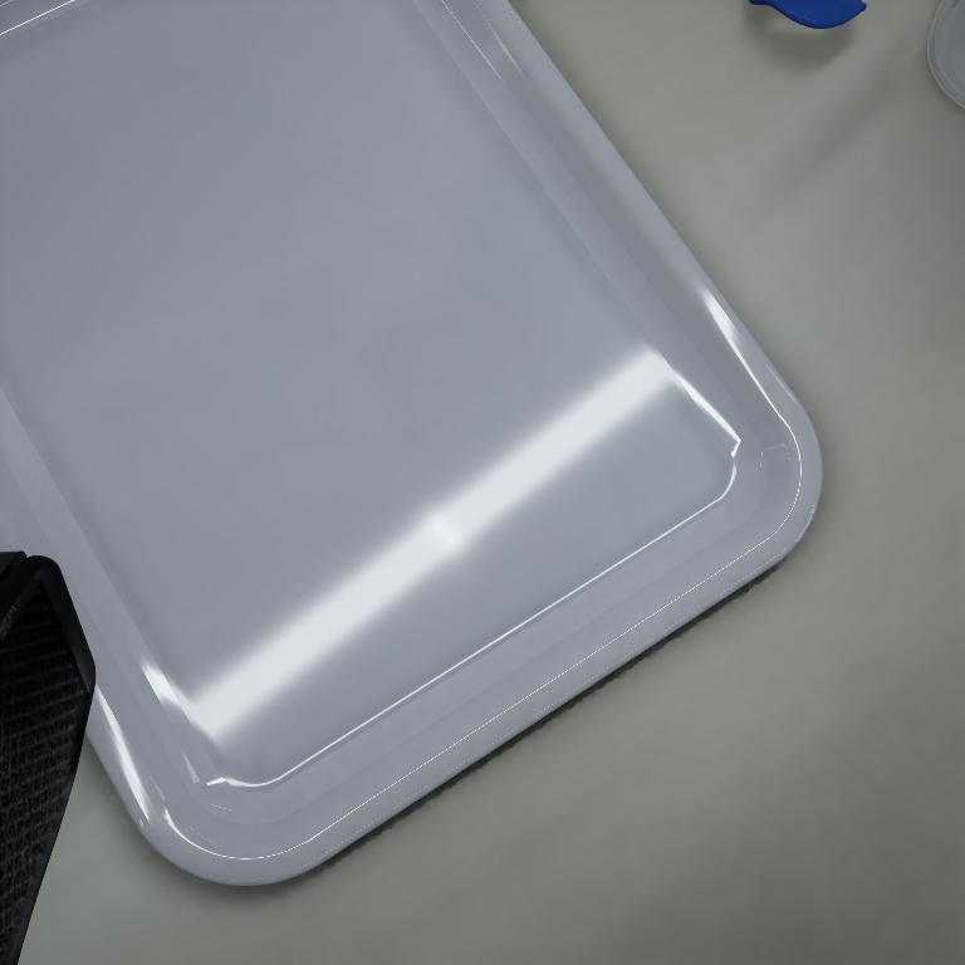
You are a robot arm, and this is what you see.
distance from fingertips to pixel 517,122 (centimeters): 22
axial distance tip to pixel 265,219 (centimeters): 19
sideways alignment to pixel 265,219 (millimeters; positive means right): -64
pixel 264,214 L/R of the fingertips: left
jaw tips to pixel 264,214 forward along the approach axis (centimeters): 19
